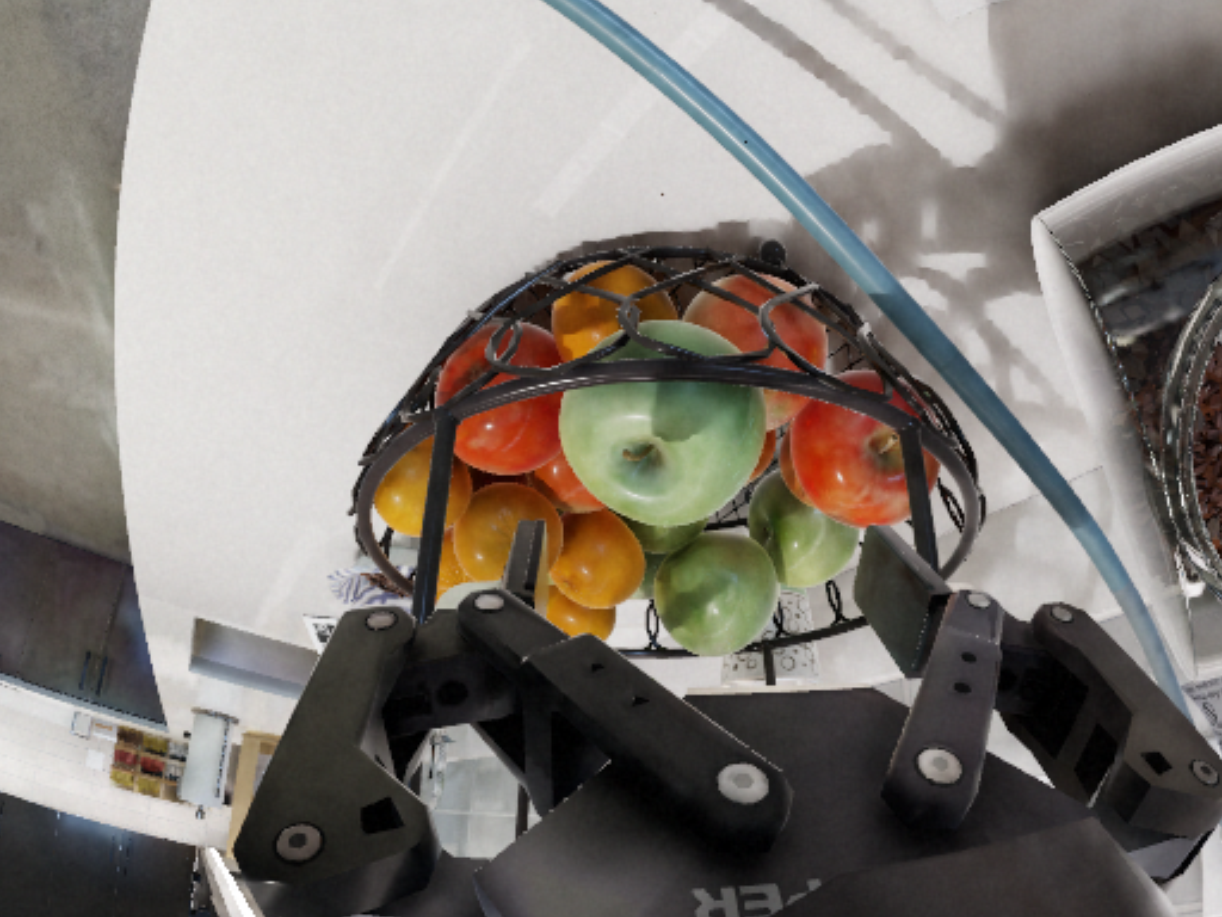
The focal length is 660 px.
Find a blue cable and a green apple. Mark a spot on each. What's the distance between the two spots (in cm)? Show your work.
Blue cable: at (1025, 454), depth ≈ 14.9 cm
Green apple: at (717, 428), depth ≈ 19.4 cm
Gap across the image ≈ 7.9 cm
Depth gap = 19.4 - 14.9 = 4.5 cm
Straight-line distance = √(gap across the image² + depth gap²) = √(7.9² + 4.5²) = 9.1 cm
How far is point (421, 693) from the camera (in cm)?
10.8
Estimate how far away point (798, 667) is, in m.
0.465
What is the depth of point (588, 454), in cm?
21.1
